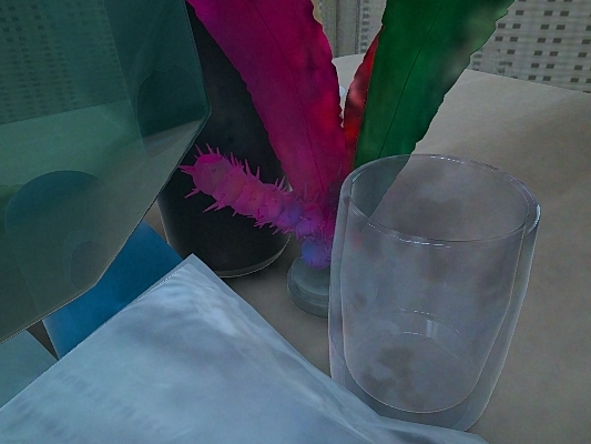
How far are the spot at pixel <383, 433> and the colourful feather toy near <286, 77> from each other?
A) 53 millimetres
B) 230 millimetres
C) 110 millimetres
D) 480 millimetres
C

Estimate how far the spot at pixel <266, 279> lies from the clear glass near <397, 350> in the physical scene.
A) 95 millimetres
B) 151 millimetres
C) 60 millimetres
A

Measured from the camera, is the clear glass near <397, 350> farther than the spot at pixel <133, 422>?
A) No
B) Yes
B

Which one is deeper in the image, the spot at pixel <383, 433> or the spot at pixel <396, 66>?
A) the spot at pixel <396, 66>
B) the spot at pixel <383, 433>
A

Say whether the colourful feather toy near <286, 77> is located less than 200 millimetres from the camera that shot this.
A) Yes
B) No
A

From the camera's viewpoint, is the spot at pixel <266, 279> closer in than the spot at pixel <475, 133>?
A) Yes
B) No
A

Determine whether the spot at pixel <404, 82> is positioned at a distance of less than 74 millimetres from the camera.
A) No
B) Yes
A

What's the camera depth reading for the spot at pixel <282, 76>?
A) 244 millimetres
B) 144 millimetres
B

